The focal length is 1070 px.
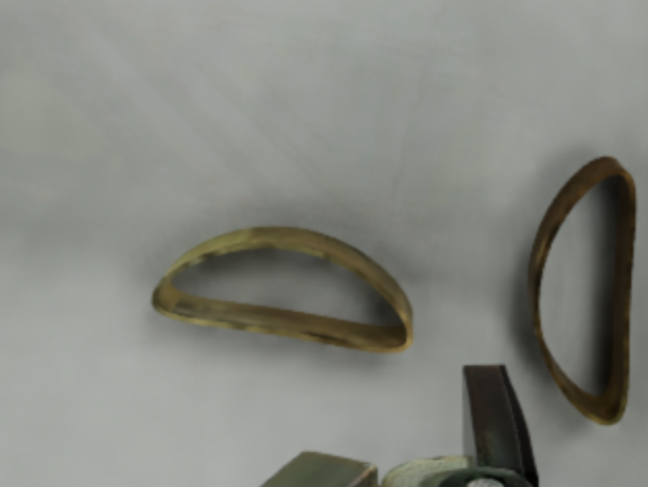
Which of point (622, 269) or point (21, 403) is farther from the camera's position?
point (21, 403)

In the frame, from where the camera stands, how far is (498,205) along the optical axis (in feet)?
0.703

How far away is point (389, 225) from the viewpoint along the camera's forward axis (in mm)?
217

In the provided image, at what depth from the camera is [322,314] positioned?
224mm

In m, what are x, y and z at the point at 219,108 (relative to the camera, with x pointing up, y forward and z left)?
(0.027, 0.213, 0.021)

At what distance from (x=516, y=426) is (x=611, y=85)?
0.089 meters

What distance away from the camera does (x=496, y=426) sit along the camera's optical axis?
14.3 cm

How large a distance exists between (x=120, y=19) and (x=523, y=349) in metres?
0.106

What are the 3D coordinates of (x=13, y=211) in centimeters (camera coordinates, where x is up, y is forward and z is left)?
(0.7, 22.3, 6.4)

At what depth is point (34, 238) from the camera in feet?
0.734

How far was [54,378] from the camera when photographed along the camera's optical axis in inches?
9.14

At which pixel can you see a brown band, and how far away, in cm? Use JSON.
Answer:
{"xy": [188, 304], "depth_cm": 22.0}

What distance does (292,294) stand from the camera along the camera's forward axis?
8.77 inches

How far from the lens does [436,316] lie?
22.2 cm

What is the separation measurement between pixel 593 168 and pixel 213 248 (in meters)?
0.076

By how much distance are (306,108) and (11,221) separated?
0.215 feet

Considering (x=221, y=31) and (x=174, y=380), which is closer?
(x=221, y=31)
